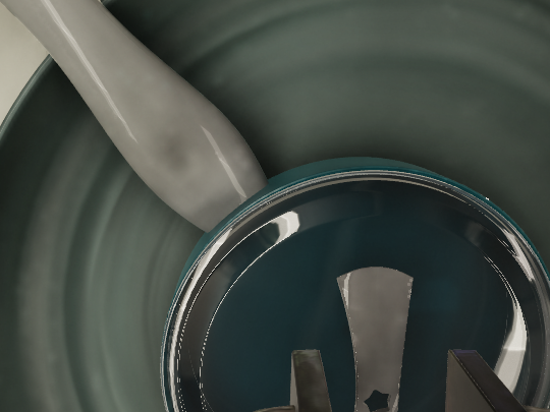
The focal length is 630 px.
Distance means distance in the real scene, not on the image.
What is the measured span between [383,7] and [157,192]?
0.278ft

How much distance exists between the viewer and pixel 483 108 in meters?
0.19

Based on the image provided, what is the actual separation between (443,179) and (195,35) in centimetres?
8.0

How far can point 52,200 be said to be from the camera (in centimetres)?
18.5

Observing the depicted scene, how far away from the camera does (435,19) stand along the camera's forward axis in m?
0.19

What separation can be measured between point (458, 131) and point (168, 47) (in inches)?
3.60

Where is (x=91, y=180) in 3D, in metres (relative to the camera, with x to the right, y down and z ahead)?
(-0.056, -0.008, 0.188)

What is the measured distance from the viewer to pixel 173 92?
0.514ft

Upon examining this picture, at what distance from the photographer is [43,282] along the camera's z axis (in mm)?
191

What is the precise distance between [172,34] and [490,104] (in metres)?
0.10

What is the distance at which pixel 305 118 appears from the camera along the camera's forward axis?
0.19m

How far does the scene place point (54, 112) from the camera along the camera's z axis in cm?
17.0

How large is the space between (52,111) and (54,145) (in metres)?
0.01

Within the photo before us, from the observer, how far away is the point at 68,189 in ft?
0.61

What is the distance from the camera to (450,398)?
0.16m

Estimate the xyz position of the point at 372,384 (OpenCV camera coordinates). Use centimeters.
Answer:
(2.4, 4.5, 15.8)

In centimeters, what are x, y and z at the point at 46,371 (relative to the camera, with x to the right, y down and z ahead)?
(-7.3, 5.3, 19.7)

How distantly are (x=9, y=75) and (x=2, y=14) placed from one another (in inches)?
0.72
